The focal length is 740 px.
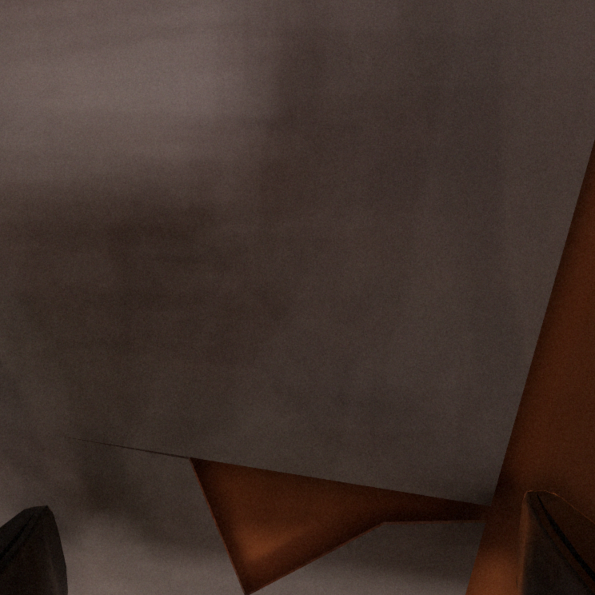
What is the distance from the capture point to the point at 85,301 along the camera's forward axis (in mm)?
90

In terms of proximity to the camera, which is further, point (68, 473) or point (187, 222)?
point (68, 473)

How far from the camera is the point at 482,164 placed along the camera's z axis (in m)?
0.075

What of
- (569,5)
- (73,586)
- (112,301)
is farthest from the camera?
(73,586)

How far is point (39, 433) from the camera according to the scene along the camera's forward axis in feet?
0.336

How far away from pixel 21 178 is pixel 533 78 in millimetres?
55

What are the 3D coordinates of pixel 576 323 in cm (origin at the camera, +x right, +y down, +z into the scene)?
(3.3, 0.3, 8.9)

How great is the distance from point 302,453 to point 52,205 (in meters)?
0.044

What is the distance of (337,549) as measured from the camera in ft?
0.347

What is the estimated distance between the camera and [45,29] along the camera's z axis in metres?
0.074

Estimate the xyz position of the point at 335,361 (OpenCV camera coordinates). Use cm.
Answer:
(0.5, 0.8, 9.0)

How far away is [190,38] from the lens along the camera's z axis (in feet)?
0.237

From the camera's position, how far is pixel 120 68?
7.5cm

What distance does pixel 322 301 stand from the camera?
0.086m

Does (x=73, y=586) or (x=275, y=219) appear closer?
(x=275, y=219)

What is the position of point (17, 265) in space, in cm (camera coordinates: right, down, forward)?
(-3.4, -0.4, 8.9)

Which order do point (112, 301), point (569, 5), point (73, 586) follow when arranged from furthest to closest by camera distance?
1. point (73, 586)
2. point (112, 301)
3. point (569, 5)

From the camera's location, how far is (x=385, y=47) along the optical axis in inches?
2.77

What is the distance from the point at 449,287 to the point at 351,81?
1.00 inches

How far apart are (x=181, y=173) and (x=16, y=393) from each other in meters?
0.041

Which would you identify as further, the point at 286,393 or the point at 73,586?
the point at 73,586

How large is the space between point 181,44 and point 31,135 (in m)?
0.020
